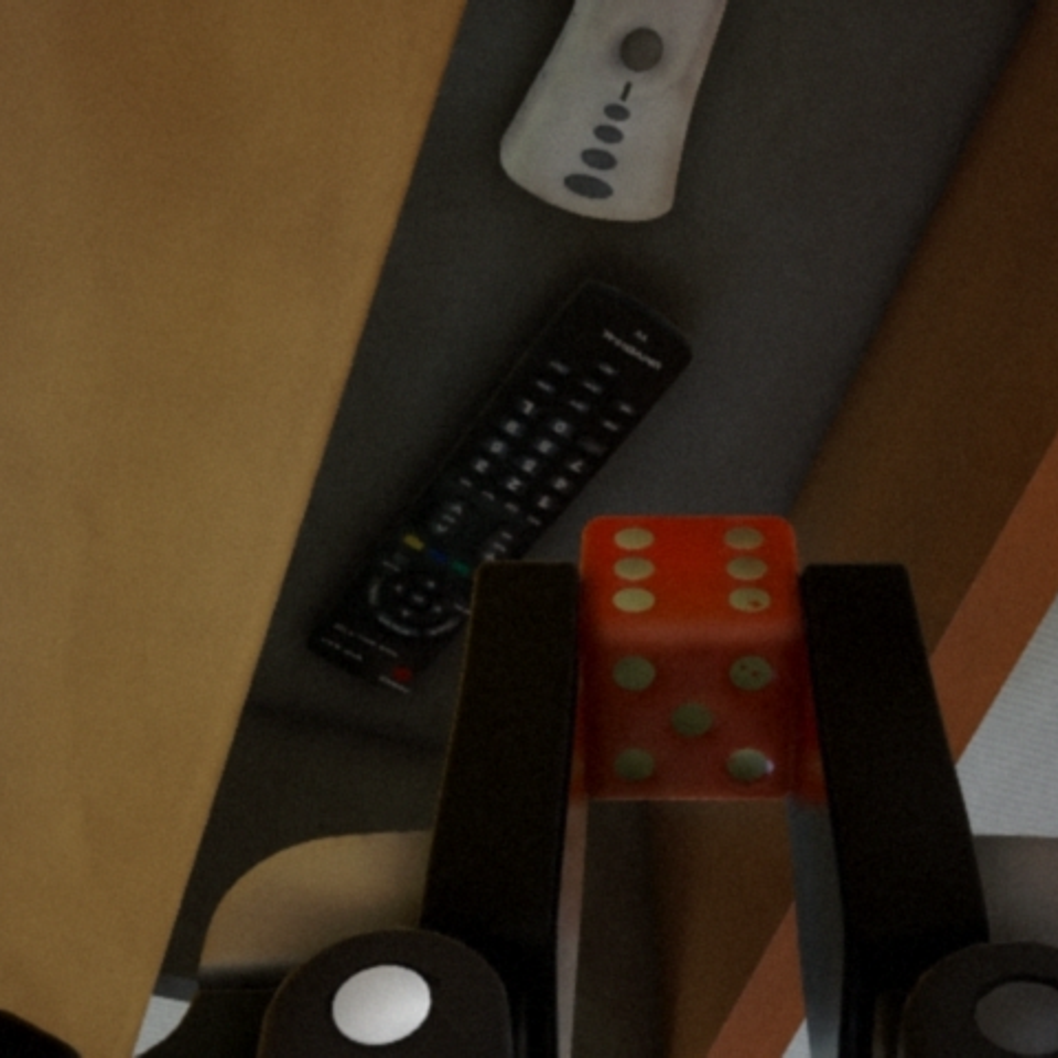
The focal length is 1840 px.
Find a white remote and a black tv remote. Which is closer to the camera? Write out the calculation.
White remote: pixel (622, 162), depth ~ 62.3 cm
Black tv remote: pixel (446, 534), depth ~ 71.4 cm
Depths: 62.3 < 71.4
Answer: white remote
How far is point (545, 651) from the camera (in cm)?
11.6
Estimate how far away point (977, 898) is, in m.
0.097
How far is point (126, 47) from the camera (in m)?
0.162
